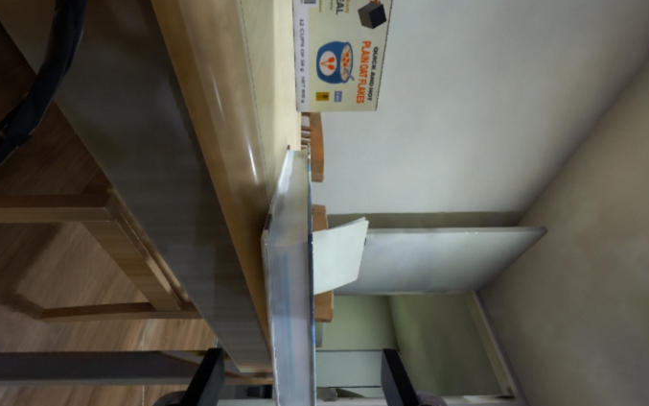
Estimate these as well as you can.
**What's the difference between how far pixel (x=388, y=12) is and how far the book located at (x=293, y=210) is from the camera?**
About 37.8 cm further away.

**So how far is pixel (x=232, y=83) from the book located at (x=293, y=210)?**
Approximately 9.8 cm.

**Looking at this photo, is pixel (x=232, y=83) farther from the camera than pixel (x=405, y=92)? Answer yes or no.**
no

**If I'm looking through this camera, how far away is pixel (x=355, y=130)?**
I'd say 170.9 cm.

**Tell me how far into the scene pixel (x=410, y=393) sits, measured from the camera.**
It's roughly 12.0 cm from the lens.

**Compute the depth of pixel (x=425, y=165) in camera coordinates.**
192.3 cm.

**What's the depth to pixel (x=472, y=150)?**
Roughly 185.7 cm from the viewpoint.

